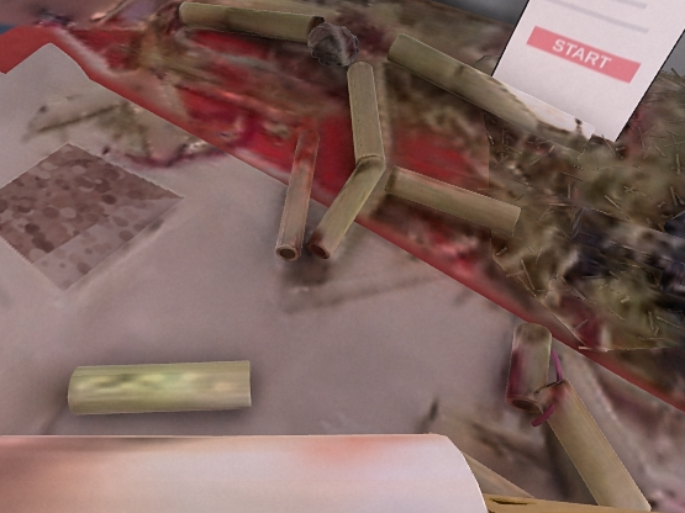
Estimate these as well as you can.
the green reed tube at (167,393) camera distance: 17.6 cm
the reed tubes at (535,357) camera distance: 20.8 cm
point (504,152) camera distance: 28.4 cm
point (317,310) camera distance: 22.0 cm
